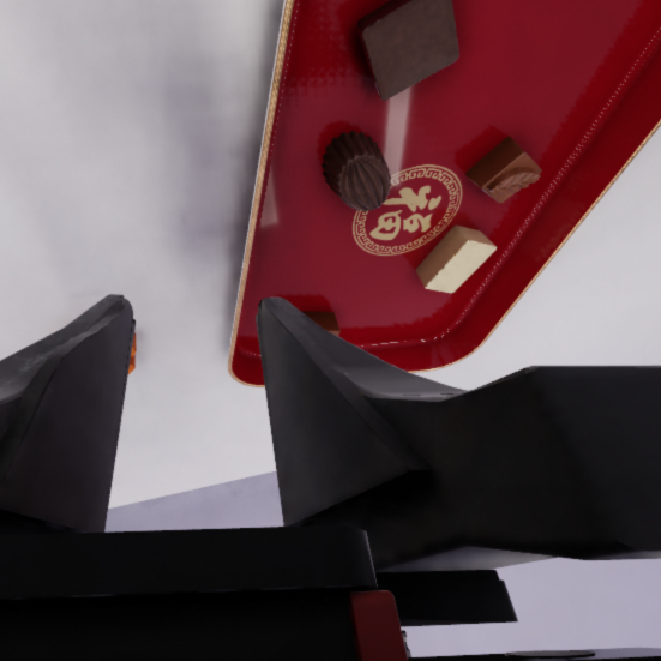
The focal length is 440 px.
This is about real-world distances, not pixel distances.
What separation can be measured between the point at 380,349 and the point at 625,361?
0.270 metres

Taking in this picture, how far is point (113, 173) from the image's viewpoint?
15.6 cm

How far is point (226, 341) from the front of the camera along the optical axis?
27.1 cm

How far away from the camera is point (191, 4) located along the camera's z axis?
121 millimetres

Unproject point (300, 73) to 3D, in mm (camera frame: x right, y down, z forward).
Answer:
(-14, -96, 150)

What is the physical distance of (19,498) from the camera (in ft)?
0.183

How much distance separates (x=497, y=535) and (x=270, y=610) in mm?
25

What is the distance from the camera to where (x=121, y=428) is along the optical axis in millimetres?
316

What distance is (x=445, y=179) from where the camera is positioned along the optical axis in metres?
0.219

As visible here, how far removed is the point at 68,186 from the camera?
6.02 inches

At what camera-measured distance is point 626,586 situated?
46.5 cm

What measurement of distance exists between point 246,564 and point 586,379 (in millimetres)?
30

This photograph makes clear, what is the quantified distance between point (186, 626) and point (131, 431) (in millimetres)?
337

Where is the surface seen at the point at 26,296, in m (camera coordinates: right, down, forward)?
(-0.154, -0.018, 0.189)
